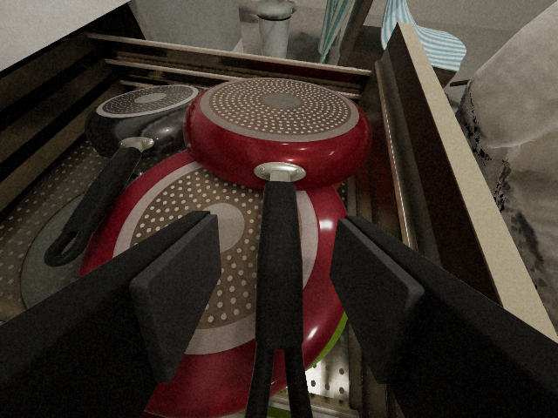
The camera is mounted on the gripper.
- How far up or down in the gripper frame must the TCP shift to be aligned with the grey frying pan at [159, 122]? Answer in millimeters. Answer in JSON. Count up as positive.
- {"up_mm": 82}
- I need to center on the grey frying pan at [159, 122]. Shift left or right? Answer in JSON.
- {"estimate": "left"}
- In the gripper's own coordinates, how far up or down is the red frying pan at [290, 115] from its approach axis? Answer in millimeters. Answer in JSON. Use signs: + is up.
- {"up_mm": 81}
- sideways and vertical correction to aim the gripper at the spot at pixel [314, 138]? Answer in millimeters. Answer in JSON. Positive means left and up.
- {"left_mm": -38, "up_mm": 52}
